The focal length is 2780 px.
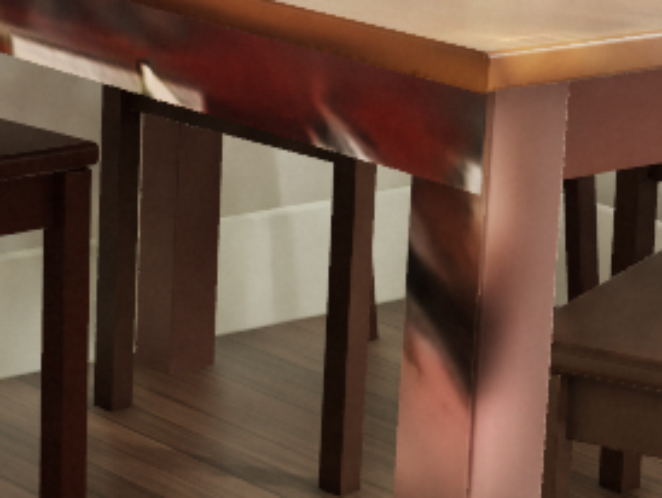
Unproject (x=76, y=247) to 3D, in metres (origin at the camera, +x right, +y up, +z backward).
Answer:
(-0.257, 0.001, -2.808)

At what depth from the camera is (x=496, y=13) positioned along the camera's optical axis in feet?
6.43

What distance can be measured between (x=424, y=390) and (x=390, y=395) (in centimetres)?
160.3

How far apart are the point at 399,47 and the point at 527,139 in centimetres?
10.8

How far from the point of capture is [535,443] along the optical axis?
1972 millimetres

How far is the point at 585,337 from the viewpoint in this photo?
2.25 m

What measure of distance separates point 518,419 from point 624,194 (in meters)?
1.23

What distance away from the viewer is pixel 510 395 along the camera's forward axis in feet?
6.38

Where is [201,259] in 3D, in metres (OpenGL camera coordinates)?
(-0.167, -0.014, -3.587)

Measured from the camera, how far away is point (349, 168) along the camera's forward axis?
3089 mm

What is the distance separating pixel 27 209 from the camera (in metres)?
2.77

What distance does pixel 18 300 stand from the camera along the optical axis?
352.6cm

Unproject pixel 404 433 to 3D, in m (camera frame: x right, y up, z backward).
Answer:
(0.052, -0.131, -1.978)

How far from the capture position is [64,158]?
277.7cm

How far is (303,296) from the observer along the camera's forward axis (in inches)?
151.76
